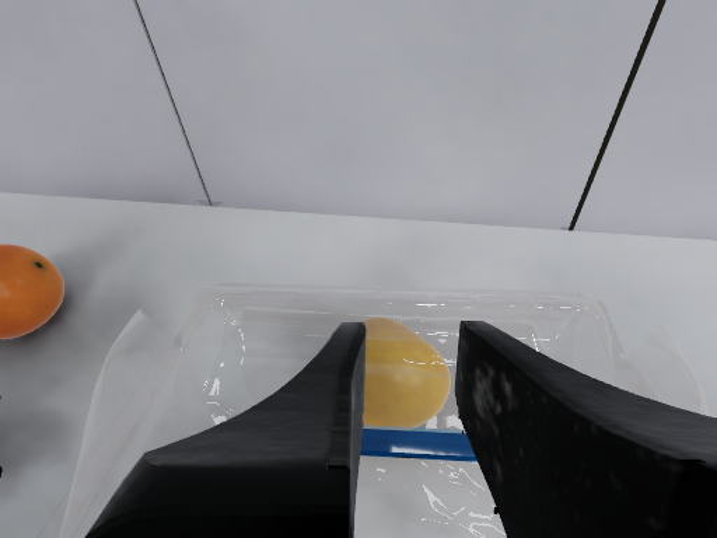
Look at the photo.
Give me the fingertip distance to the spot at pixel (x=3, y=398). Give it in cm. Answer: 36.5 centimeters
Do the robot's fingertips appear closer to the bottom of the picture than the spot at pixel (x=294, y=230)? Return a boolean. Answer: True
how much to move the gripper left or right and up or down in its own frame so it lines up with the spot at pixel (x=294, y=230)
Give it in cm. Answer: 8.2 centimeters left; 3.9 centimeters down
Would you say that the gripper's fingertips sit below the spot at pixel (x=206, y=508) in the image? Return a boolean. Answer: False
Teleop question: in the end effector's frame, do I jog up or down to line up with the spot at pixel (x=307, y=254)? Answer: Down
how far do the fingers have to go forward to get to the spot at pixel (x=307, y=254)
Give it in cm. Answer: 29.9 centimeters
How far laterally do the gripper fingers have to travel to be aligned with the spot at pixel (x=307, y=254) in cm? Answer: 6.5 centimeters left
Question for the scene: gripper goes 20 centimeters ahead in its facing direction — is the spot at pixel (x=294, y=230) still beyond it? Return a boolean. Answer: True
